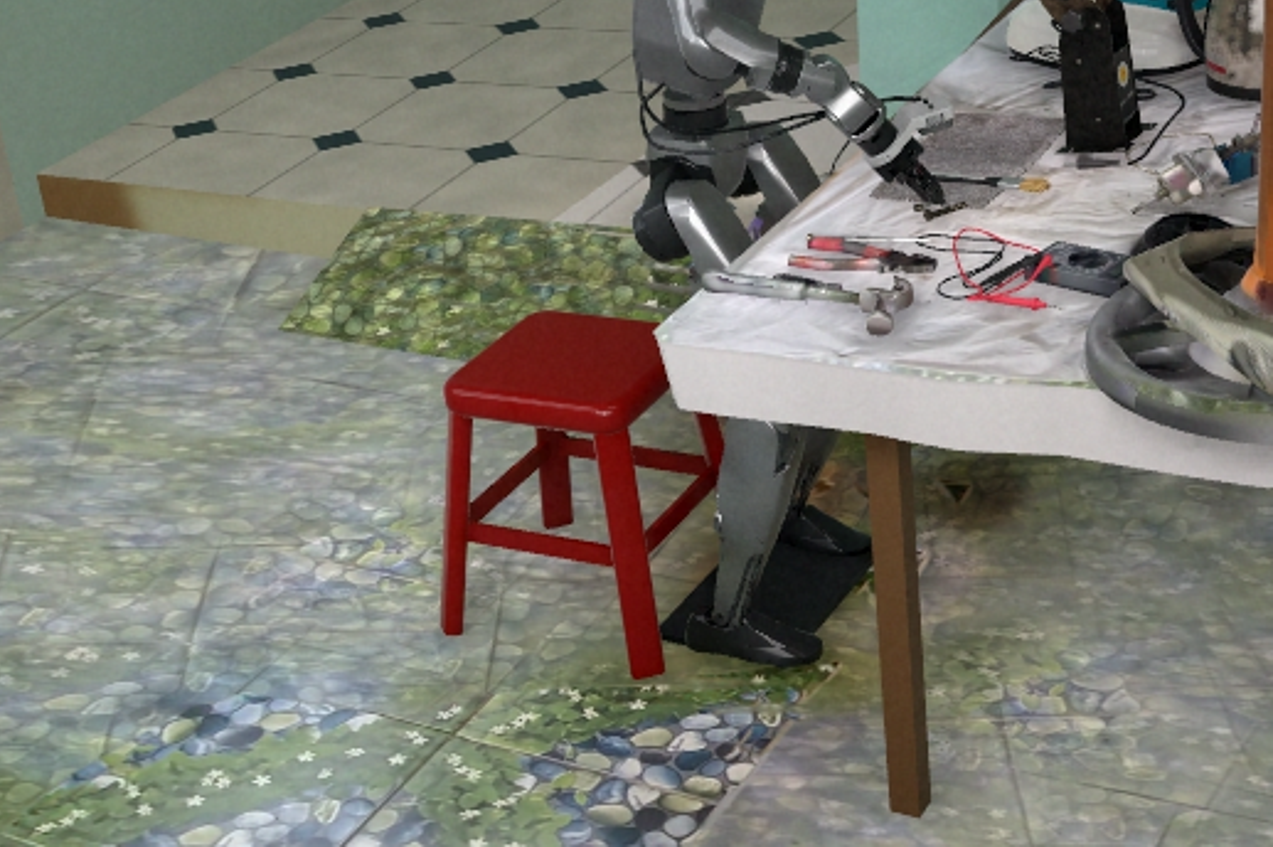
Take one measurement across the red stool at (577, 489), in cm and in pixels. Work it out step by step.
Physical size ≈ 36.7 cm
Edges: (446, 469), (694, 508)
Apparent size = √((694 - 446)² + (508 - 469)²) = 251 px
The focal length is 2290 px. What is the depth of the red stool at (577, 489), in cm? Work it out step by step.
Depth = focal length · physical size / apparent size = 2290 · 36.7 / 251 = 334.8 cm
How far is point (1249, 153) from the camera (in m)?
2.84
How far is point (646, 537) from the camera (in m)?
3.23
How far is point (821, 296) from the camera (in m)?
2.67
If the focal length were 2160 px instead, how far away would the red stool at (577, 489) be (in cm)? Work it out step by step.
Depth = focal length · physical size / apparent size = 2160 · 36.7 / 251 = 315.8 cm
